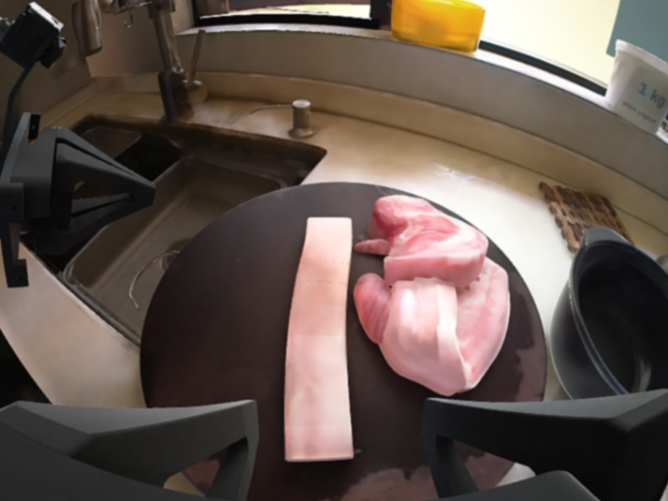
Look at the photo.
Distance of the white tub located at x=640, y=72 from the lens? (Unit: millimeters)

Approximately 263mm.

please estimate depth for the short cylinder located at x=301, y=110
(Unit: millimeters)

Approximately 452mm.

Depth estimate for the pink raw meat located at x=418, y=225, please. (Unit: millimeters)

Approximately 265mm.

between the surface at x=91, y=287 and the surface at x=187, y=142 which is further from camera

The surface at x=187, y=142.

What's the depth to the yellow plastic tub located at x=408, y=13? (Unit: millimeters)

Approximately 379mm.

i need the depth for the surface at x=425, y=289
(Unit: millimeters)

Approximately 213mm.

